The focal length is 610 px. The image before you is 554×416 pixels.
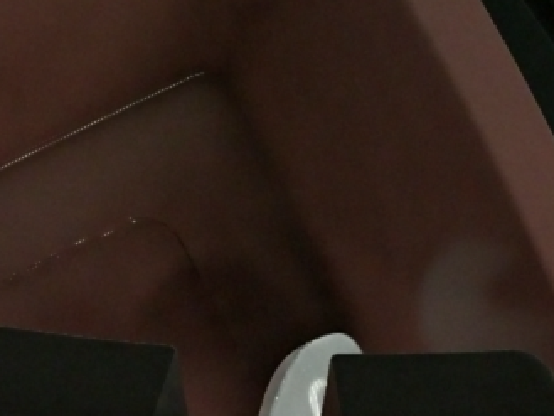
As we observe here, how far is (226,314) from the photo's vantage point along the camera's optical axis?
0.175 metres

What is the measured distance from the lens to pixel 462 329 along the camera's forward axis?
0.131 metres

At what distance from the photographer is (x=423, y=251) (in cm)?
13.1

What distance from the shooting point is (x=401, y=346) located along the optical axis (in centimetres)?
16.0

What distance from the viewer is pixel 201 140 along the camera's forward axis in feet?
0.576

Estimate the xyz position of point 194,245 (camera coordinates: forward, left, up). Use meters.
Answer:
(0.174, 0.024, -0.011)

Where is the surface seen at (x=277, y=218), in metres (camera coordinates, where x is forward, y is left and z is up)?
(0.179, 0.000, -0.003)

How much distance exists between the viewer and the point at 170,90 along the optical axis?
175mm

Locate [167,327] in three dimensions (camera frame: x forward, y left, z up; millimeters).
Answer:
(174, 32, -35)

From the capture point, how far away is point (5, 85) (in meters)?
0.133

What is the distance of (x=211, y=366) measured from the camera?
176 mm

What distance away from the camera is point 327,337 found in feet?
0.492
